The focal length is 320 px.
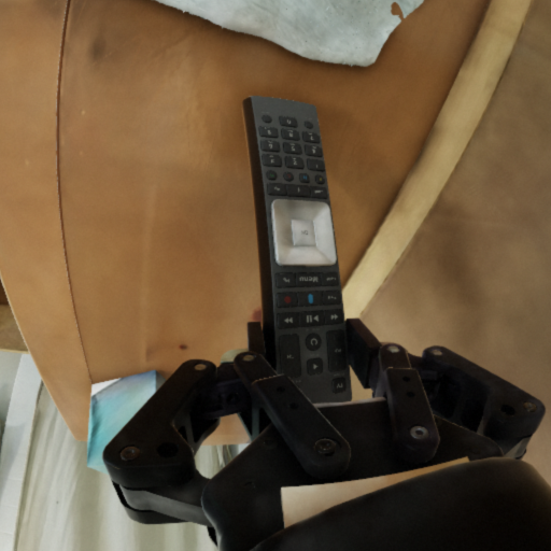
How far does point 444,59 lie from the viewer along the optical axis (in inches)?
7.91

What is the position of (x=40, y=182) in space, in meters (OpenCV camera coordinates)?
(-0.184, -0.078, 0.201)

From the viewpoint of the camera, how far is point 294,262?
15.8cm

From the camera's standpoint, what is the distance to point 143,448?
6.9cm

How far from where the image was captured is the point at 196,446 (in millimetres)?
100

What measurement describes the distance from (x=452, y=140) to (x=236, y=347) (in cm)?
33.3

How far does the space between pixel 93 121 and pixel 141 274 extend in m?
0.15

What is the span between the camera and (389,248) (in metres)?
0.30

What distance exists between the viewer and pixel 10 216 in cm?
20.9

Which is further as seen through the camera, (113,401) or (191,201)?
(113,401)

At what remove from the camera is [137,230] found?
25.7 cm

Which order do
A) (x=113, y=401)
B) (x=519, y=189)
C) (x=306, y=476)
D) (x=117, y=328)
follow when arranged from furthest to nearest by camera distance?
(x=113, y=401), (x=117, y=328), (x=519, y=189), (x=306, y=476)

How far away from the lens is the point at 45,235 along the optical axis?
0.763ft

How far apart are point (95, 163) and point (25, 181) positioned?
6.5 centimetres

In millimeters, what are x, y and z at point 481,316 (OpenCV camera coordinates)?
(154, 28, 206)

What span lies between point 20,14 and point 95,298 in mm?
271

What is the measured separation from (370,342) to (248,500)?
0.312 ft

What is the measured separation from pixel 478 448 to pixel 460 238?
0.20m

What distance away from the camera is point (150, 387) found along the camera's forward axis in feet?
1.25

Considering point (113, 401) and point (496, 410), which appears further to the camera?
point (113, 401)

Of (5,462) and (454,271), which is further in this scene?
(5,462)

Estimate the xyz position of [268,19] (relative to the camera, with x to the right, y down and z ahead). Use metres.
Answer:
(-0.001, -0.157, 0.155)

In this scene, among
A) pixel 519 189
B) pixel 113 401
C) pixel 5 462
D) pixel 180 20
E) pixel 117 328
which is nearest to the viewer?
pixel 180 20
